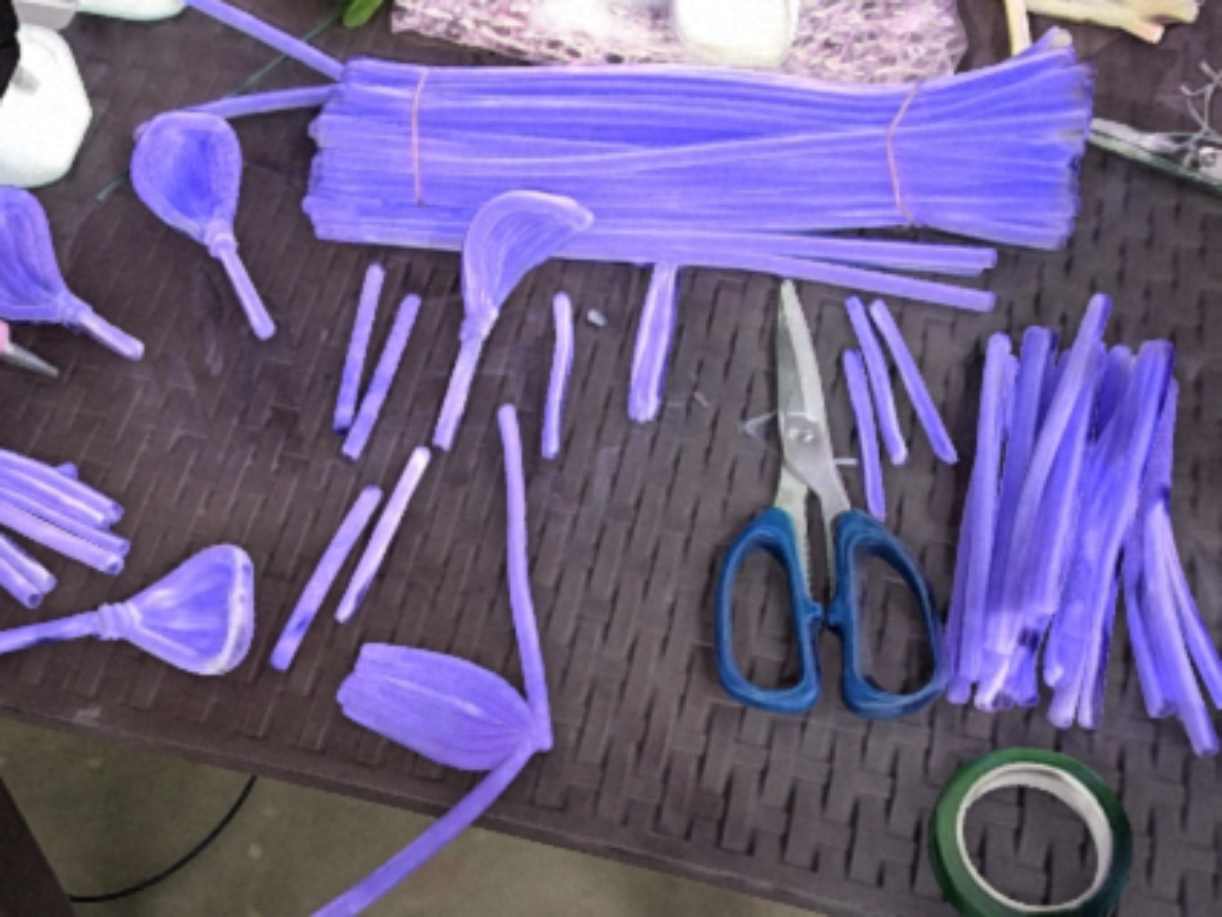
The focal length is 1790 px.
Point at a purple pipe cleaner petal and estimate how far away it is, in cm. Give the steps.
Position in the image: (439, 710)
Opposite edges: (381, 643), (553, 743)
Size in the image = √((553 - 381)² + (743 - 643)²) = 199 px
Physical size ≈ 6.7 cm
Distance from the camera = focal length × physical size / size in the image = 1790 × 6.7 / 199 = 60.3 cm
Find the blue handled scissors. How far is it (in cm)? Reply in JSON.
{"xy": [791, 497], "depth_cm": 63.4}
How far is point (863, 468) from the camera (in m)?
0.643
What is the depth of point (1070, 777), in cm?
56.4
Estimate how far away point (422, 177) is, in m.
0.712
